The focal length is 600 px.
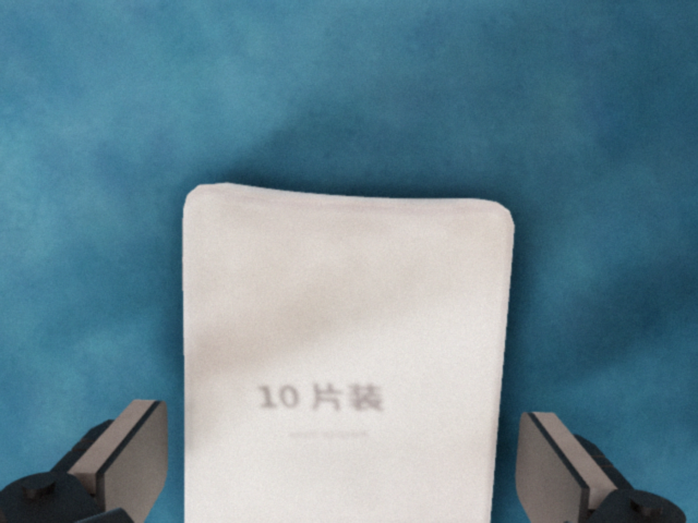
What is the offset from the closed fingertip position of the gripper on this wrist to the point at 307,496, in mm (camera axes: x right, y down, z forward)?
(-9, 16, -1)

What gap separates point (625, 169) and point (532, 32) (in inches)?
1.72

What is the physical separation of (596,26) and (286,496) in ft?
0.469

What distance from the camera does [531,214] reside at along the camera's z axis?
0.524 ft

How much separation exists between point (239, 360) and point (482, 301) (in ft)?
0.198

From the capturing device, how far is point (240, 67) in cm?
15.3

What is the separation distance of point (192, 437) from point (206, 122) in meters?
0.080

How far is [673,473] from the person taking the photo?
0.172m

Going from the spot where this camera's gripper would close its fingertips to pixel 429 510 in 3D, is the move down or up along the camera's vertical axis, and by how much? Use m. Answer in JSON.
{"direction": "down", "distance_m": 0.020}

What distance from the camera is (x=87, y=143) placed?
15.6 centimetres

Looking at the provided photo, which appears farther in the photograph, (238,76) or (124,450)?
(238,76)

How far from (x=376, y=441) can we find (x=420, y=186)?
67mm

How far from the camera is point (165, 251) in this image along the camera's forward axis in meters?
0.161

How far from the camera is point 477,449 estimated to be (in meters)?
0.148

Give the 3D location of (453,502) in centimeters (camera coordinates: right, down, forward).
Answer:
(2.6, 6.1, 15.0)

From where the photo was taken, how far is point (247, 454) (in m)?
0.148

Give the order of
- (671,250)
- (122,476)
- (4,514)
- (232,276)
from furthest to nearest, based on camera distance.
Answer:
(671,250)
(232,276)
(122,476)
(4,514)

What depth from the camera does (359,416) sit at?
14.7 centimetres

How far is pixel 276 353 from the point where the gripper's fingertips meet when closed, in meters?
0.027

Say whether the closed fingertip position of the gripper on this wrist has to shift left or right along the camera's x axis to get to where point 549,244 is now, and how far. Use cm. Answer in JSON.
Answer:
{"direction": "right", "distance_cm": 5.6}

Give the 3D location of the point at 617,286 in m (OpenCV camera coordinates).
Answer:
(0.074, 0.007, 0.163)

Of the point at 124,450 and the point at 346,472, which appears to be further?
the point at 346,472

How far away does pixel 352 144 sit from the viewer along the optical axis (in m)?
0.157

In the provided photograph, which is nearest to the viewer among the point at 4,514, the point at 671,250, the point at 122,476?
the point at 4,514

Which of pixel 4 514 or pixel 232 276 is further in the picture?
pixel 232 276

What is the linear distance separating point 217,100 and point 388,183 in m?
0.050

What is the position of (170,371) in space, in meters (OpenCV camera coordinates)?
(-0.050, 0.031, 0.166)
